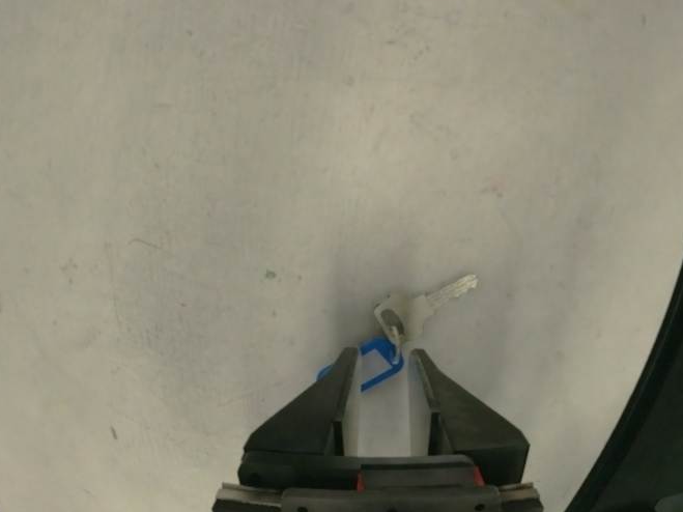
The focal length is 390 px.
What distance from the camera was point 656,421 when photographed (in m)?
0.193

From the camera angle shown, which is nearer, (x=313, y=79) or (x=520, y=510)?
(x=520, y=510)

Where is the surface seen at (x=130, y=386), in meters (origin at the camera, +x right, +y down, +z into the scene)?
(-0.135, 0.081, 0.216)

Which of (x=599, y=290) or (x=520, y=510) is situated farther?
(x=599, y=290)

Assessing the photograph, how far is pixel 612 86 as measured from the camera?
0.458ft

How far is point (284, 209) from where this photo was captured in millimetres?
173

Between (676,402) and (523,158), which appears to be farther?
(676,402)

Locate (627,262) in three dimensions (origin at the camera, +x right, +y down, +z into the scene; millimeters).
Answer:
(147, 3, 165)

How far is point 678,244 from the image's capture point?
158 mm

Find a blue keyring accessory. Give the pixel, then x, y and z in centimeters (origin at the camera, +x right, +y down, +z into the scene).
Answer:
(374, 351), at (1.6, 4.6, 18.6)

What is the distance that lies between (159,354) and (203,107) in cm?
13.7

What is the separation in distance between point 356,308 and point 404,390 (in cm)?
5.5

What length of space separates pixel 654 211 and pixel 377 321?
155mm

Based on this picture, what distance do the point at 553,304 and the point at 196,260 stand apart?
0.179m

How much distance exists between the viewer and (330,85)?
0.154 metres

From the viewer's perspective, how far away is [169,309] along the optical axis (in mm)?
194

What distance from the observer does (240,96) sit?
158 millimetres

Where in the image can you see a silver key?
(425, 308)

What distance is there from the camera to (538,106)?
0.484 feet
